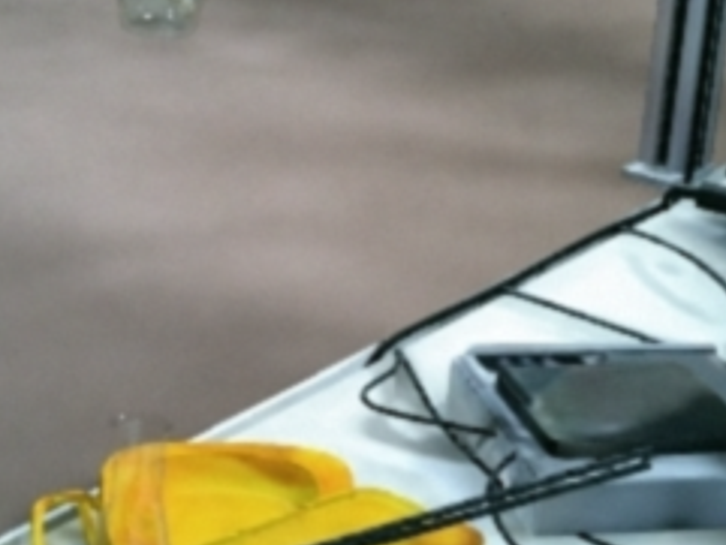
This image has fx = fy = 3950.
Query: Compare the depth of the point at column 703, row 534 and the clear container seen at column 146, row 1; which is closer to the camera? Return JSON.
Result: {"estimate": "point at column 703, row 534"}
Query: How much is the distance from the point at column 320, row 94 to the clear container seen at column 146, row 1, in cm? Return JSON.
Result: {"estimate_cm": 16}
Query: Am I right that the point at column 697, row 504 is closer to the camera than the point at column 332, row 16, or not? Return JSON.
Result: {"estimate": true}
